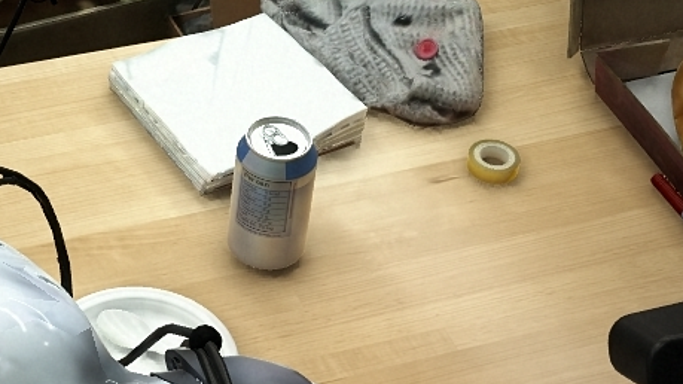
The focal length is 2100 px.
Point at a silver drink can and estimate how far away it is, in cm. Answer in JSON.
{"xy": [277, 201], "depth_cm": 168.0}
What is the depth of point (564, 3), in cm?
205.5
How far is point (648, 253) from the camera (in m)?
1.775
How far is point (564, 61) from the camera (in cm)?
198.1
